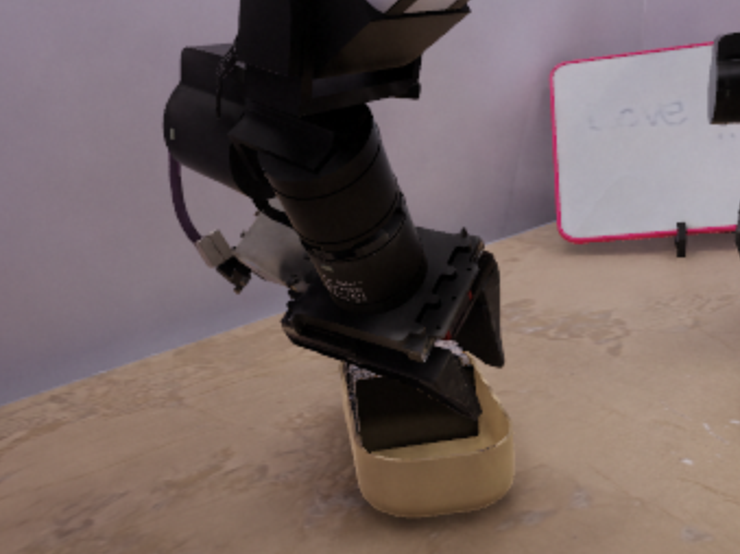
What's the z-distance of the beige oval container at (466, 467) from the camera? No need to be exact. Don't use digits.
fifty centimetres
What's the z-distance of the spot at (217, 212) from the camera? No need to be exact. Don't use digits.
eighty-nine centimetres
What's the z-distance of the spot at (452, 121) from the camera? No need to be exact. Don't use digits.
one hundred nine centimetres
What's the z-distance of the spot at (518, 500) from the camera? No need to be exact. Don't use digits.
fifty-two centimetres
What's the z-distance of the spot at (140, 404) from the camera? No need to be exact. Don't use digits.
seventy-one centimetres
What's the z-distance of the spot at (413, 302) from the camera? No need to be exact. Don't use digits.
forty-five centimetres
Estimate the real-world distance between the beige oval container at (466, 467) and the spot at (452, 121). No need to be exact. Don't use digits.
sixty-seven centimetres
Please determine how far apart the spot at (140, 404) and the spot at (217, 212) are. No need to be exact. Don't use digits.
twenty-five centimetres
